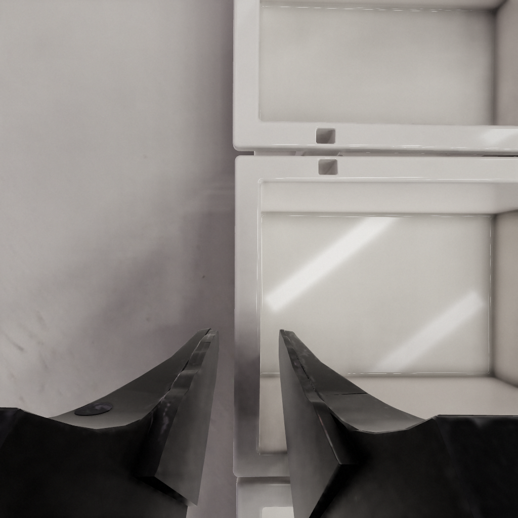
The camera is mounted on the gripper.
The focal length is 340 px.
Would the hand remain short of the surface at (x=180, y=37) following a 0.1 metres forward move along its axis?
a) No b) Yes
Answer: b) Yes
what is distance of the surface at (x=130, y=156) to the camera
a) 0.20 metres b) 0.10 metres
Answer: a) 0.20 metres
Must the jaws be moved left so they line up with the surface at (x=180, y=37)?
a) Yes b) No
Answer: a) Yes
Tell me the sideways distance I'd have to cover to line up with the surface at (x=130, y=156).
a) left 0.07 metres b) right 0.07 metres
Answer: a) left 0.07 metres
